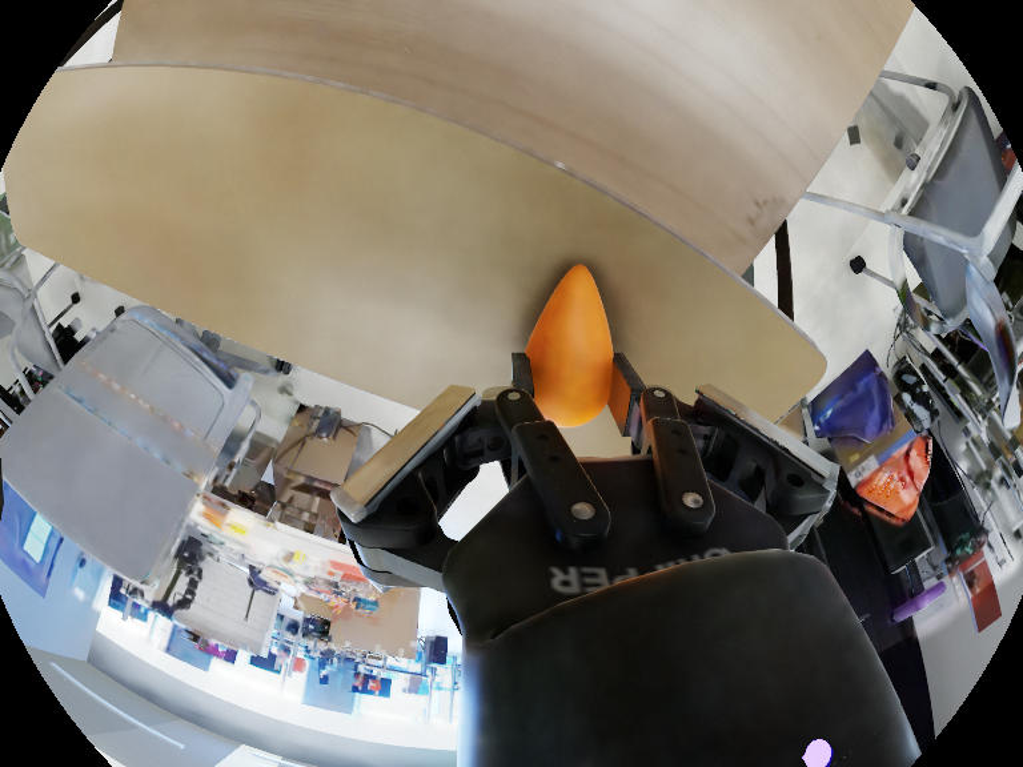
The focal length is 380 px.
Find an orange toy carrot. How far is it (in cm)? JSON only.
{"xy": [554, 342], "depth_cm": 14.8}
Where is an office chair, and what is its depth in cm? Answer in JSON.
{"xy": [108, 493], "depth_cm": 42.1}
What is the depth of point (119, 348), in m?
0.586
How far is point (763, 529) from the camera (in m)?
0.073
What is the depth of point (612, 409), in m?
0.159
